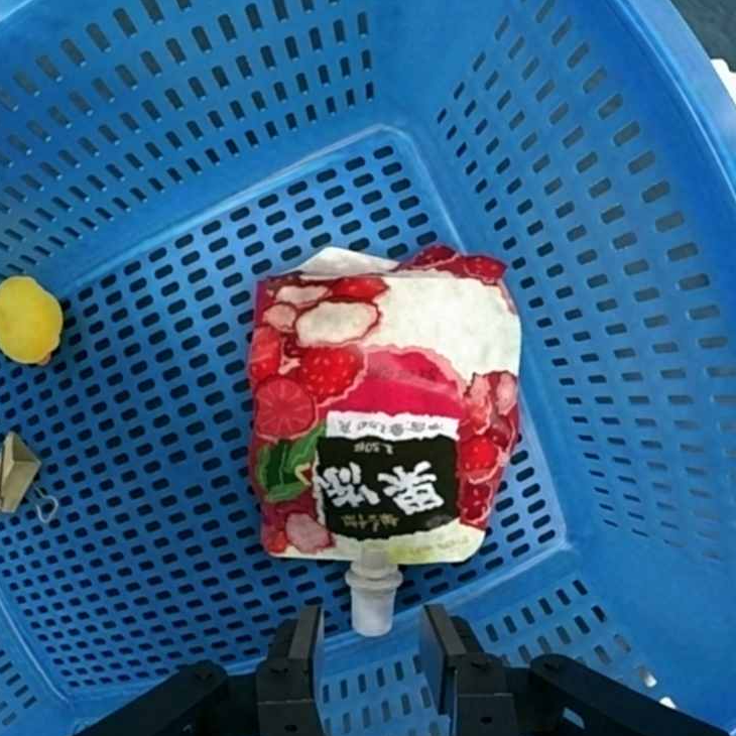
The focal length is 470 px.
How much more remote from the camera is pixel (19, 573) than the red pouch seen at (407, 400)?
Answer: about 2.4 cm
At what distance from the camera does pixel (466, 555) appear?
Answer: about 15.7 cm
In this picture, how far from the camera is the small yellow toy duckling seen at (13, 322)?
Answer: about 13.3 cm
